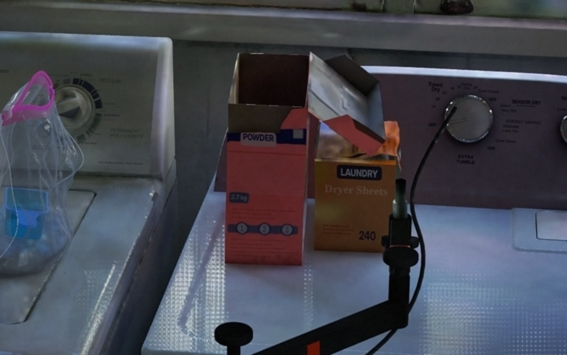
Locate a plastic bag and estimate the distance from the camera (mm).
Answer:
[34,168], 2205 mm

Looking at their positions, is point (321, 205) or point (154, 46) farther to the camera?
point (154, 46)

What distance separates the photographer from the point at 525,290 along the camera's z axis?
86.53 inches

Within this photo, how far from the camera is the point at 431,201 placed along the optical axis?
246.1cm

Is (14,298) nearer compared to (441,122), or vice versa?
(14,298)

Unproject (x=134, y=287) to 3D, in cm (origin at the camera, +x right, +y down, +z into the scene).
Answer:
(-19.7, 14.5, 229.8)

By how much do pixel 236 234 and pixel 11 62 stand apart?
1.650 ft

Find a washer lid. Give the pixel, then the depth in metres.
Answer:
(19, 287), 2.175 metres

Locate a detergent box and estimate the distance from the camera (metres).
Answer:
(272,101), 2.408 metres

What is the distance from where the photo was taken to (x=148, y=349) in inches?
79.69

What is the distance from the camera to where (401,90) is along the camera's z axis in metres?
2.481

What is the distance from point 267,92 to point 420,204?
273 millimetres

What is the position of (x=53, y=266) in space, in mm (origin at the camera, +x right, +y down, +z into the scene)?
(-297, 115, 2242)

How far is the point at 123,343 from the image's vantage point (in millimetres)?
2226

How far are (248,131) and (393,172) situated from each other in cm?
20.5

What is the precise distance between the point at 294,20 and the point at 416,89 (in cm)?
30.4

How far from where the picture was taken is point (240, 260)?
2258 millimetres

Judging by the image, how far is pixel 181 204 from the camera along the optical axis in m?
2.854

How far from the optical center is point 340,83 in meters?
2.366
